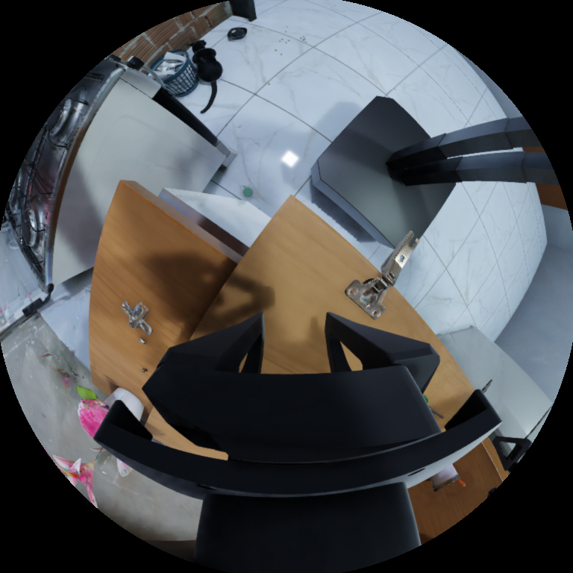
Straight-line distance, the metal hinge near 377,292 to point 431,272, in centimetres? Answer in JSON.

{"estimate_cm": 135.7}

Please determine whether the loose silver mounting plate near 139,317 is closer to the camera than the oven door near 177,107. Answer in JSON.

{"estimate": true}

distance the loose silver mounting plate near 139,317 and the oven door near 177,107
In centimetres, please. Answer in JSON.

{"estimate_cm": 50.6}

